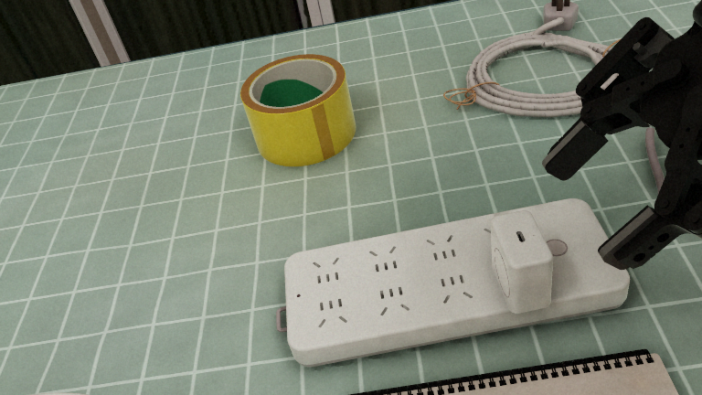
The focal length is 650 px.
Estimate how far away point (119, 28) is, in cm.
151.5
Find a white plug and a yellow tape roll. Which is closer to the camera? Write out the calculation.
White plug: pixel (521, 273), depth ≈ 38.6 cm
Yellow tape roll: pixel (281, 95), depth ≈ 65.0 cm
Comparison: 38.6 < 65.0
Closer: white plug
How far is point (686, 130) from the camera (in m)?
0.331
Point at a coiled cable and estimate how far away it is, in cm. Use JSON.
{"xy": [508, 101], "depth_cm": 60.7}
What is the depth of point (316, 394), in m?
0.426
